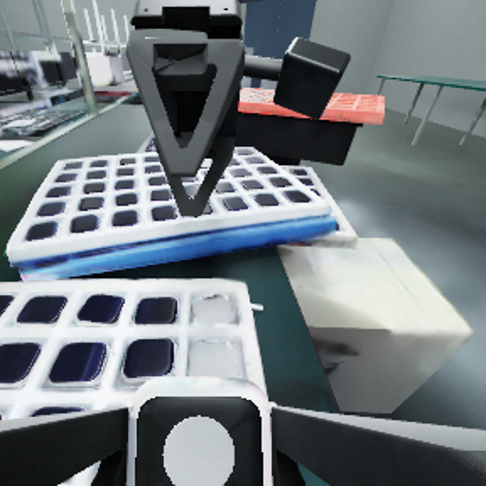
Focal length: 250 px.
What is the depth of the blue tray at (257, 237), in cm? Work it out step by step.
True span ~ 46.8 cm
Opposite edges: (20, 273), (337, 226)
Span in the image = sqrt((337 - 20)**2 + (273 - 226)**2) = 320 px
Depth = focal length * true span / span in the image = 250 * 46.8 / 320 = 36.6 cm
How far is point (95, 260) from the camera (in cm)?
34.1
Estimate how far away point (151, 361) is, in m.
0.22
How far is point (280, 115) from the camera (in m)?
0.69
